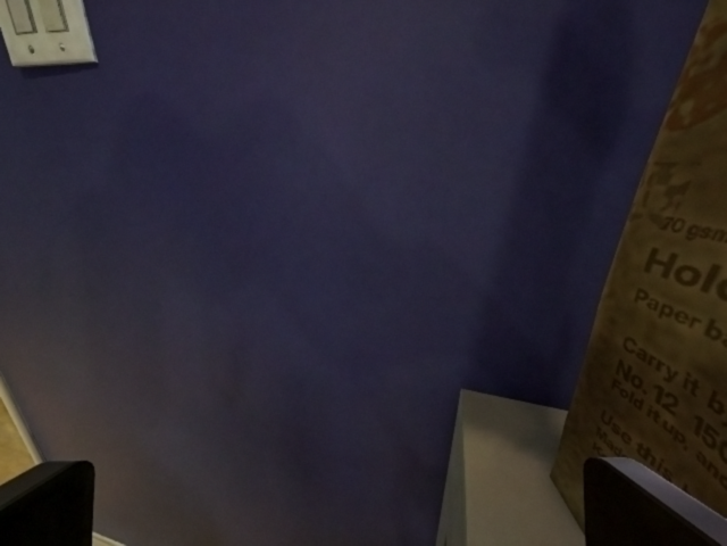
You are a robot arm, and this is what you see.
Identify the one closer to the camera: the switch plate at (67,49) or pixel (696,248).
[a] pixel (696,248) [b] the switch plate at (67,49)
a
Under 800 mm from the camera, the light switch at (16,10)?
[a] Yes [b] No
a
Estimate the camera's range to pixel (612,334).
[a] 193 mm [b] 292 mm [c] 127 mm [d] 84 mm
a
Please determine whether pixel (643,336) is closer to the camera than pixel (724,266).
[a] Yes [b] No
b
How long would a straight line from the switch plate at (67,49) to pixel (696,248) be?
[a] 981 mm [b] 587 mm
b
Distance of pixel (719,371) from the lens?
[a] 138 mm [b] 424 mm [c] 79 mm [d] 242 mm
a
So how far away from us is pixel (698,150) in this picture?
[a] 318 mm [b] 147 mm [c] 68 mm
b
